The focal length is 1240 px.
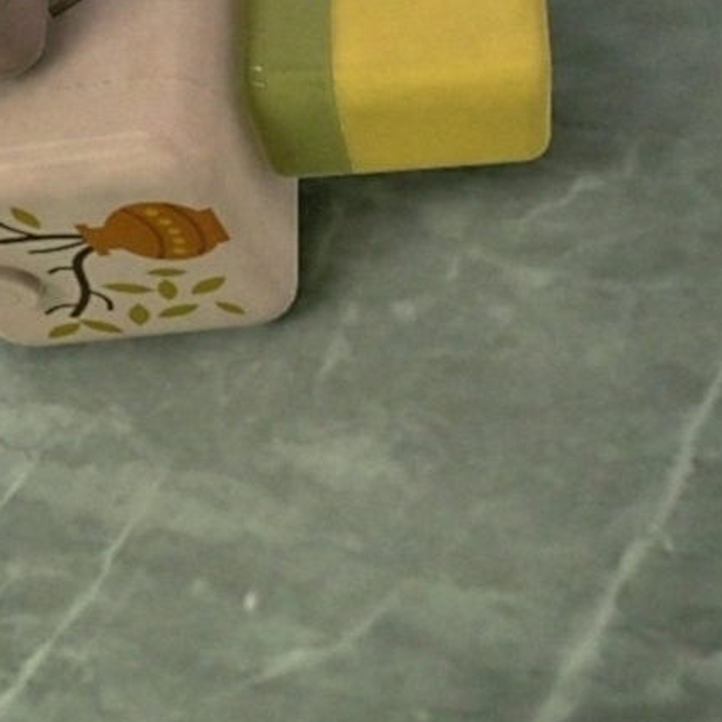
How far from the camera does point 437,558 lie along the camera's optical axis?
8.01 inches

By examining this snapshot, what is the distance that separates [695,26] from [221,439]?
0.116m

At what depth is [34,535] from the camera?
8.66 inches

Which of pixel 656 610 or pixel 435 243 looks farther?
pixel 435 243

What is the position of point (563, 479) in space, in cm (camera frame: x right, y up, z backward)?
(3.4, -2.0, -20.4)

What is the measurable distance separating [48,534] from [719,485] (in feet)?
0.378

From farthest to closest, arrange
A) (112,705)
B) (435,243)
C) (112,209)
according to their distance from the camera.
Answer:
1. (435,243)
2. (112,705)
3. (112,209)

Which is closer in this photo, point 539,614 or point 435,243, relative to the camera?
point 539,614

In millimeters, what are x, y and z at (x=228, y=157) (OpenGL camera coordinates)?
(-19, 29, -183)

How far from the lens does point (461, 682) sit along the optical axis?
0.195m

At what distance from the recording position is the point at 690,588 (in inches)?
7.61

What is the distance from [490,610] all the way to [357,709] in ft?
0.086

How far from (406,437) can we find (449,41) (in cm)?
6.7

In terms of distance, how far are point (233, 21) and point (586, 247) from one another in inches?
2.84

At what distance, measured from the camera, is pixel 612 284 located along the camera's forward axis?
21.6 centimetres

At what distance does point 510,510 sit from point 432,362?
0.030 metres

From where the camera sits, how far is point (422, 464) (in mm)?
210

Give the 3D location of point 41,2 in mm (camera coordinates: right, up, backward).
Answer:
(-45, 51, -182)

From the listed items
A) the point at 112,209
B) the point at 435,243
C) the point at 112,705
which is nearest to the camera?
the point at 112,209

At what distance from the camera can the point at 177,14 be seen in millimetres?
184

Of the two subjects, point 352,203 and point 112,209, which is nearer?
point 112,209

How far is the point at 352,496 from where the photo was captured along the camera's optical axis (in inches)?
8.30

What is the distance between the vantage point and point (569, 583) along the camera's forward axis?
0.197 metres
